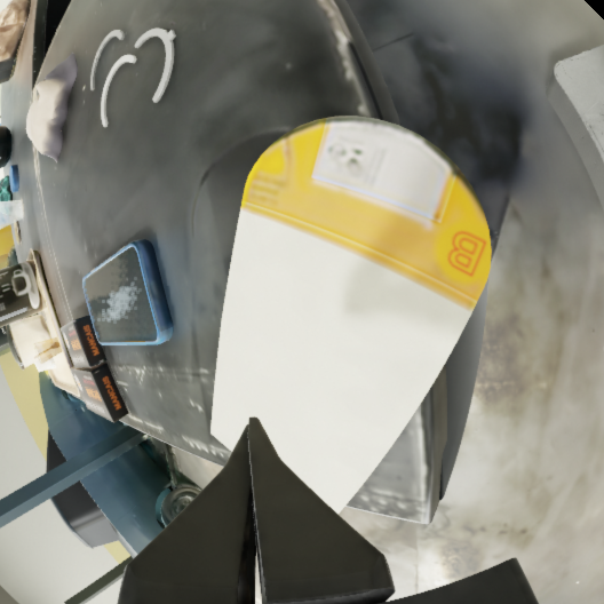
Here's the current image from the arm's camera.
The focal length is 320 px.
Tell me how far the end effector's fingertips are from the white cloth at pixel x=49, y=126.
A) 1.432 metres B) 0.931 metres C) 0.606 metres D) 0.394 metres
D
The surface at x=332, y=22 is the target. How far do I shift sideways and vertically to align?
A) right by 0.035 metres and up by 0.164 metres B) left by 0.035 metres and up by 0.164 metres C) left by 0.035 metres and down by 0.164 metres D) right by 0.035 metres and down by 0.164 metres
A
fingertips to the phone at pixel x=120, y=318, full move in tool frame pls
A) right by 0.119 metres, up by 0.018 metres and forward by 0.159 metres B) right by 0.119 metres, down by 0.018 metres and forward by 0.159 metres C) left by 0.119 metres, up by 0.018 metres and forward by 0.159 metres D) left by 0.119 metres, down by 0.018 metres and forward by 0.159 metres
D
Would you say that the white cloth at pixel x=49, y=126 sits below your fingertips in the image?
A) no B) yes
A
